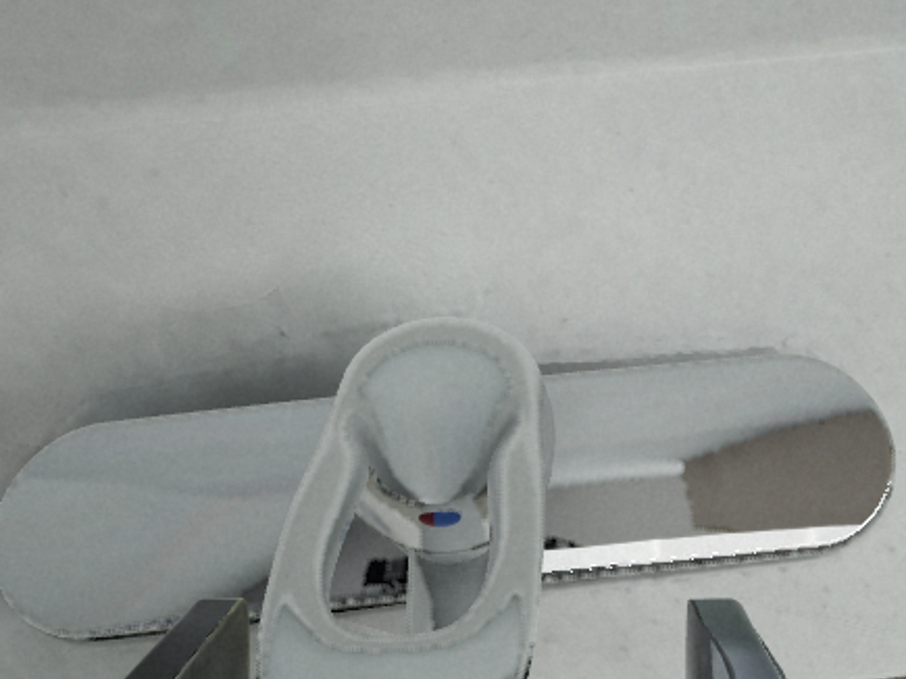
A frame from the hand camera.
- Alignment to the faucet lever handle at pixel (428, 484), two components please: lateral and vertical.
- left by 0.010 meters; up by 0.015 meters
- up or down in the picture so the gripper points at the point at (82, 169)
- up
- What distance is the faucet base plate at pixel (642, 503) from the camera at?
- 0.258 meters
- how far away is the point at (155, 480) from the camera in this shot
- 0.260 meters
